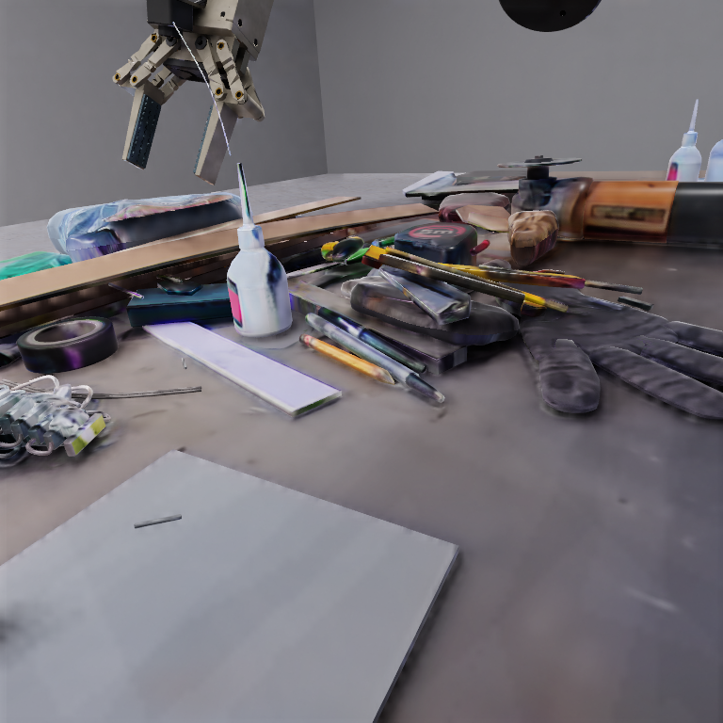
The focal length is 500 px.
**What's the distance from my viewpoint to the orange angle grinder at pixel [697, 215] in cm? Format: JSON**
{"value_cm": 49.9}

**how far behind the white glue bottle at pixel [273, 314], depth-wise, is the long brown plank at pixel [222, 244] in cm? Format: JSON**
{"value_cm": 12.2}

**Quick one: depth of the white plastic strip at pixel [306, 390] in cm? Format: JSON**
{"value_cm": 27.8}

